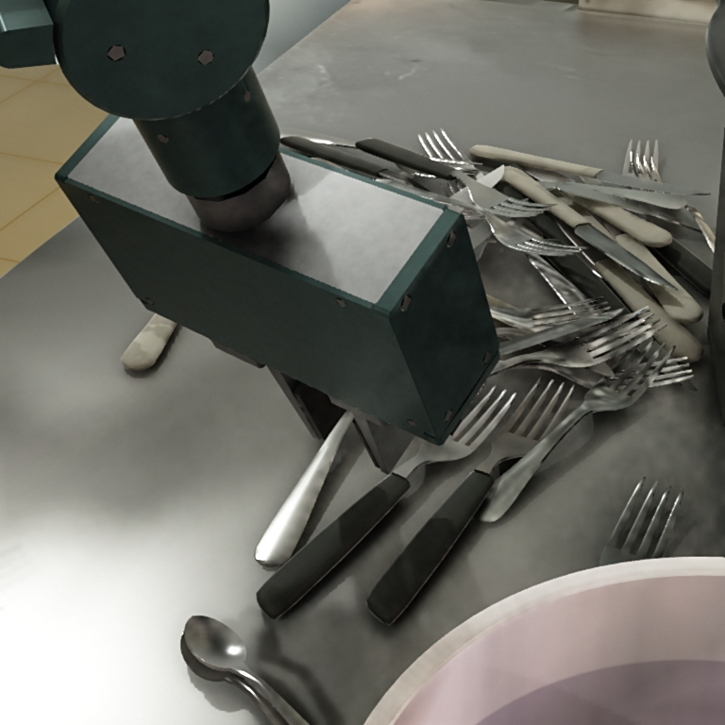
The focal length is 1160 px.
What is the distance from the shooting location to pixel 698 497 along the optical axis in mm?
544

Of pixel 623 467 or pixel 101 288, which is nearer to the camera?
pixel 623 467

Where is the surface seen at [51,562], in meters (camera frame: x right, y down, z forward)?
(-0.137, 0.088, 0.512)

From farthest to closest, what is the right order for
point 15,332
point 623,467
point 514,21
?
point 514,21, point 15,332, point 623,467

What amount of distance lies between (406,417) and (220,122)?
127mm

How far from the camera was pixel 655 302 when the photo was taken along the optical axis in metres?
0.673

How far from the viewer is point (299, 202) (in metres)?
0.384

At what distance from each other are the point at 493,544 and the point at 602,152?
435 mm

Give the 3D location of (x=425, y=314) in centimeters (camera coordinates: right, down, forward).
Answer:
(2.0, -1.5, 36.8)

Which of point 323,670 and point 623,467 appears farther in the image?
point 623,467

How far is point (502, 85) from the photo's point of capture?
97.6 cm

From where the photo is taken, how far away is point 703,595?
0.275m

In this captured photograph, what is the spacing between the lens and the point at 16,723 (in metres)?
0.440

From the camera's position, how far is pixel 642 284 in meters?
0.706

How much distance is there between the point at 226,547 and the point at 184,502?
3.8cm

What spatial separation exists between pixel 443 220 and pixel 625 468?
242 millimetres

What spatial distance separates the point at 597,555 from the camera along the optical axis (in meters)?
0.513
